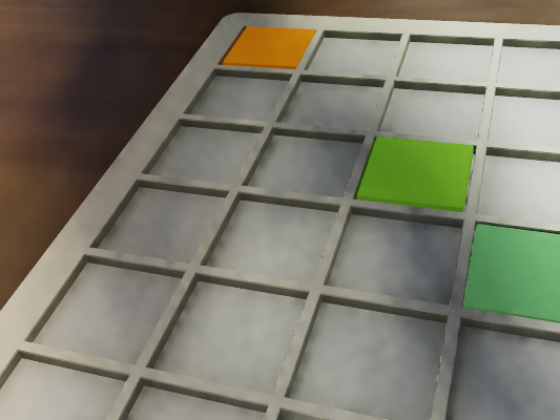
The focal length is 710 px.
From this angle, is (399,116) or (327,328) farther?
(399,116)

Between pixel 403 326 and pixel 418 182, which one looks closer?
pixel 403 326

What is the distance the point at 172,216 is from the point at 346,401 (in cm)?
7.1

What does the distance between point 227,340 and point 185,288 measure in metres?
0.017

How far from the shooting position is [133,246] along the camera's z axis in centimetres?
17.6

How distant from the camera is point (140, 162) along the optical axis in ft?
0.649

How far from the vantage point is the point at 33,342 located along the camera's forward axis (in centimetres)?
15.5

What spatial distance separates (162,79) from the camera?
0.797 ft

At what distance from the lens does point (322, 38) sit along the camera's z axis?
0.246 metres

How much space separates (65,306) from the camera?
0.534 feet

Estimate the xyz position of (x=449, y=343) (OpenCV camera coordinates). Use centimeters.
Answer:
(3.4, 2.7, 14.1)

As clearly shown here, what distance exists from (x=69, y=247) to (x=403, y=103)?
10.6cm

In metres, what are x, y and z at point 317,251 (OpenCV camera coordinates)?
(0.009, 0.010, 0.169)

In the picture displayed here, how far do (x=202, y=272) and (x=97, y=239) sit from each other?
3.2cm

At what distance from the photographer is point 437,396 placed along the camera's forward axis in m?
0.132

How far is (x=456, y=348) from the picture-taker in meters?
0.141

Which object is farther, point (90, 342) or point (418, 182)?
point (418, 182)
